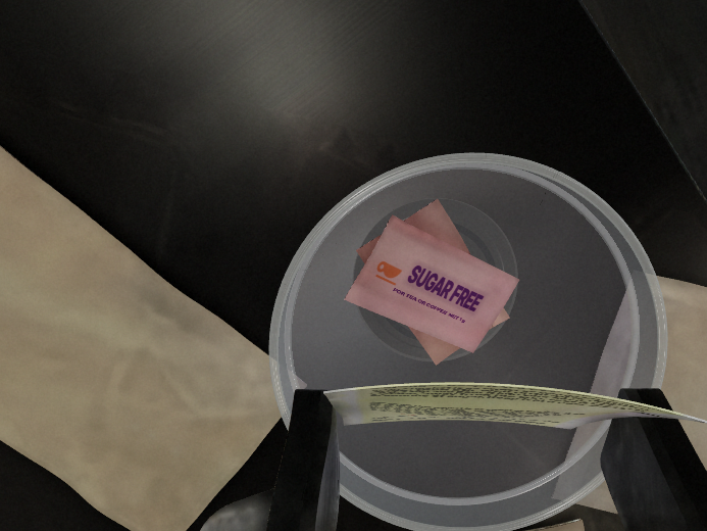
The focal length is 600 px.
What lateral correction lines the TCP up with the beige paper at pixel (x=43, y=315)?

left: 161 mm

Give me the fingertip distance to the pink packet at pixel (x=455, y=310).

110 mm

